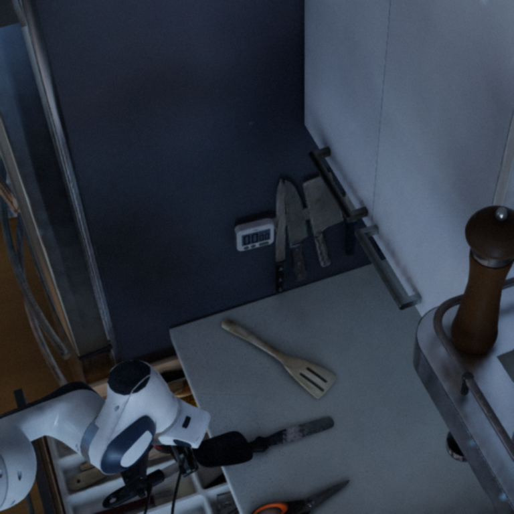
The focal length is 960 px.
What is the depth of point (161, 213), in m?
1.878
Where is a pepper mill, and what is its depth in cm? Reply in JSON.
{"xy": [494, 221], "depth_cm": 96.9}
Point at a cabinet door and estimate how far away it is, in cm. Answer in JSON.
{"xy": [346, 76], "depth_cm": 152.7}
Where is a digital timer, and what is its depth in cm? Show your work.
Location: (244, 238)
Opposite edges: (234, 239), (274, 229)
Size in pixels = √((274 − 234)² + (239 − 229)²) = 41 px
True size ≈ 8.3 cm
Depth = focal length × true size ÷ size in pixels = 960 × 8.3 ÷ 41 = 194.3 cm
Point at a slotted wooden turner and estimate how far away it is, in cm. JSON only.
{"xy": [290, 365], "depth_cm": 205.4}
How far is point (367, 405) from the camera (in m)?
2.001
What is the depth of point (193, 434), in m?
1.612
